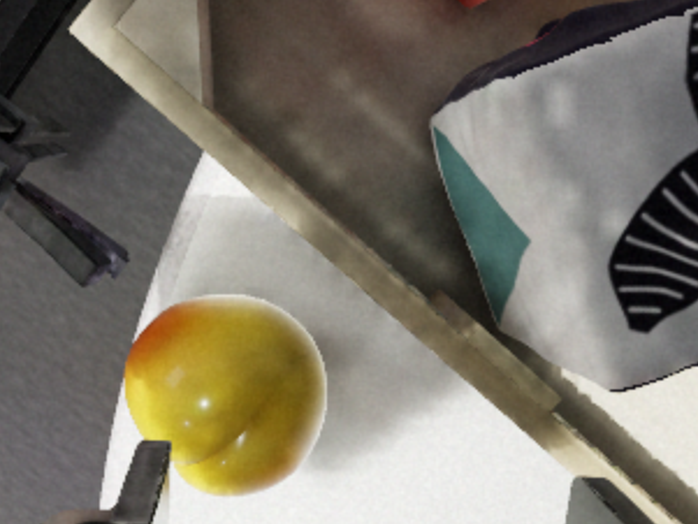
What's the camera depth reading for the yellow fruit at pixel (x=184, y=372)? Use a full sentence. The yellow fruit at pixel (x=184, y=372) is at a depth of 7.7 in.
Range to the point at (x=509, y=316)? Use a full sentence. The point at (x=509, y=316) has a depth from the camera of 9.2 in.
What's the extra depth of the point at (x=28, y=404) beyond the point at (x=502, y=239)? Use a full sentence. Measured from the camera, the point at (x=28, y=404) sits behind the point at (x=502, y=239) by 43.4 in.
the depth at the point at (x=219, y=446)? Use a full sentence. The z-distance from the camera to the point at (x=219, y=446) is 7.9 in.
please estimate depth for the point at (x=240, y=1)
Use a full sentence. The point at (x=240, y=1) is at a depth of 9.1 in.
Let me know the depth of the point at (x=265, y=68). Use a full sentence. From the viewpoint of this photo, the point at (x=265, y=68) is 9.3 in away.
Work out how far the point at (x=455, y=293) is from the camera's viewpoint. Use a full sentence. Relative to the camera, the point at (x=455, y=293) sits at a depth of 10.1 in.
